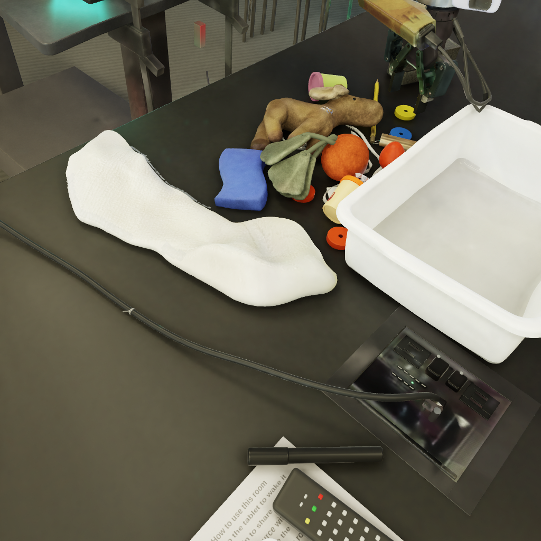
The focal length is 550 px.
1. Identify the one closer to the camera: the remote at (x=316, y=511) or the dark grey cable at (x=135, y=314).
remote
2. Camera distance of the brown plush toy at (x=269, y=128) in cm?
83.6
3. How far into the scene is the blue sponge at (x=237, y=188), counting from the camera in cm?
77.3
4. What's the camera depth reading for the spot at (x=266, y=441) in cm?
55.7
